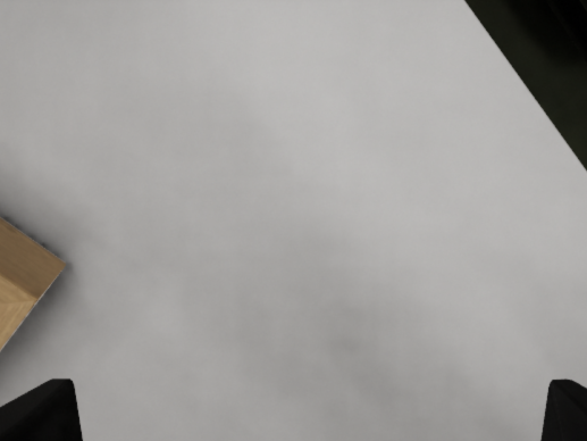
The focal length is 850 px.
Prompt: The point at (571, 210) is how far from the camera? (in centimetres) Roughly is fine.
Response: About 21 cm.

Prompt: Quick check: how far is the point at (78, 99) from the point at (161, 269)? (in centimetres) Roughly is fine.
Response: About 5 cm.

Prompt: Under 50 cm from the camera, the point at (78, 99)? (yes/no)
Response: Yes.

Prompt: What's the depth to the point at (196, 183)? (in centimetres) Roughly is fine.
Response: About 22 cm.

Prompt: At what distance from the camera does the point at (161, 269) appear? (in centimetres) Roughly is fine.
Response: About 22 cm.

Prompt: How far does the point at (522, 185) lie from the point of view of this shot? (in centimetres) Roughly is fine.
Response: About 21 cm.

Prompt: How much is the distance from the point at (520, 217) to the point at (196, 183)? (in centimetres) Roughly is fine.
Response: About 8 cm.

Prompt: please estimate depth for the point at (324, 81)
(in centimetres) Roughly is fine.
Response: About 21 cm.

